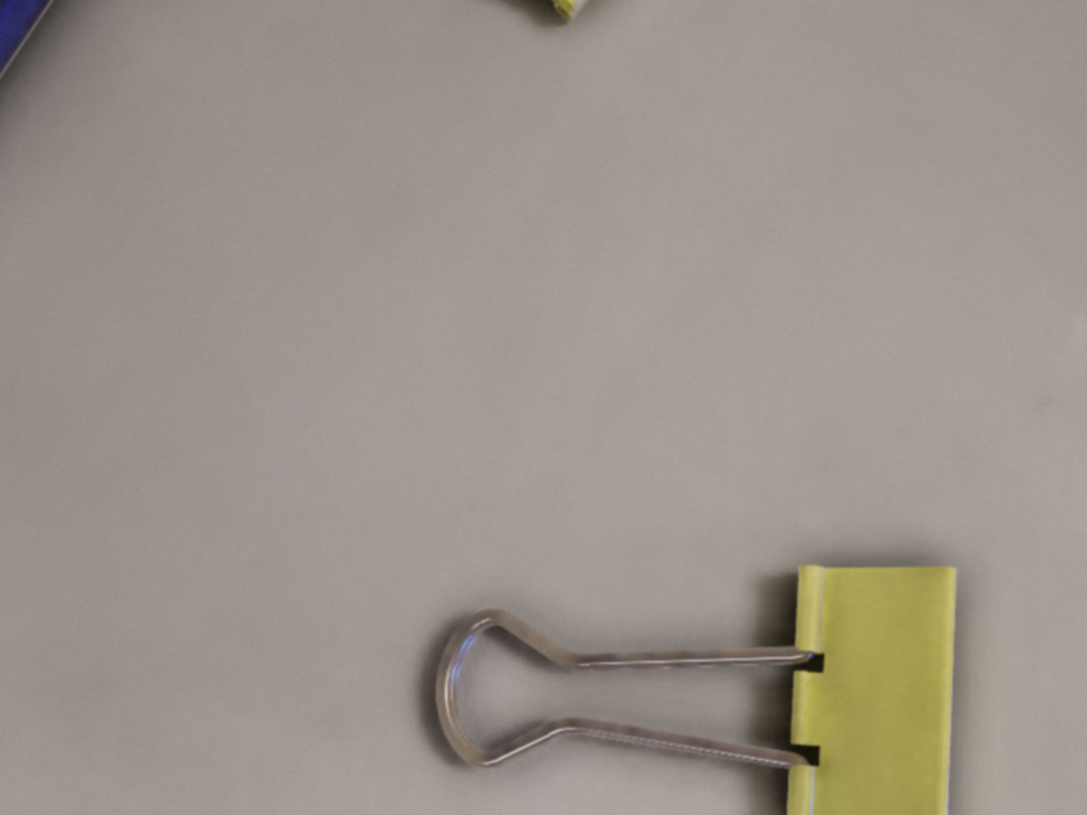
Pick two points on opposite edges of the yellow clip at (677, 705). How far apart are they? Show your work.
True span ≈ 4.7 cm
Edges: (435, 697), (950, 716)
Span in the image = √((950 - 435)² + (716 - 697)²) = 515 px
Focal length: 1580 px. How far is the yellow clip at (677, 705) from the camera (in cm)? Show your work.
Distance = focal length · true span / span in the image = 1580 · 4.7 / 515 = 14.4 cm
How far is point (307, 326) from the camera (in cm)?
15.7
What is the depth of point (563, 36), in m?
0.159
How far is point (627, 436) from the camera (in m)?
0.154
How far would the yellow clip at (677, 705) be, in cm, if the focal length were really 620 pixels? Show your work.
Distance = focal length · true span / span in the image = 620 · 4.7 / 515 = 5.7 cm
